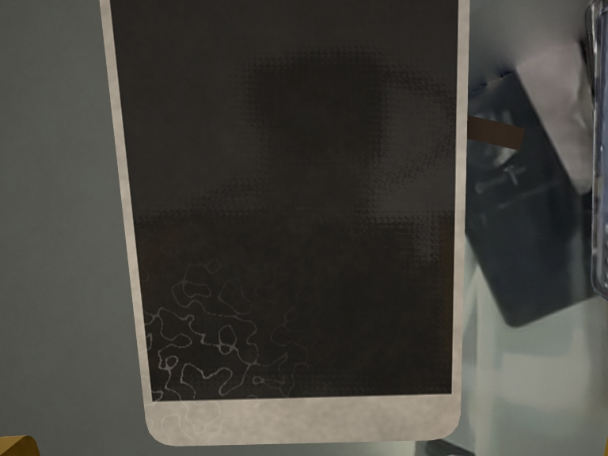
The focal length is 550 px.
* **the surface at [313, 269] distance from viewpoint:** 0.120 m
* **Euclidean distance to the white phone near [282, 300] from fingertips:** 0.036 m
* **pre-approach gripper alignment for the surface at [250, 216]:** 0.015 m to the left, then 0.026 m up
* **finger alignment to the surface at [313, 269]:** 0.001 m to the left, then 0.015 m up
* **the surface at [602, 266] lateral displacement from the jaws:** 0.159 m to the right
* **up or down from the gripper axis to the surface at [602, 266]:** down
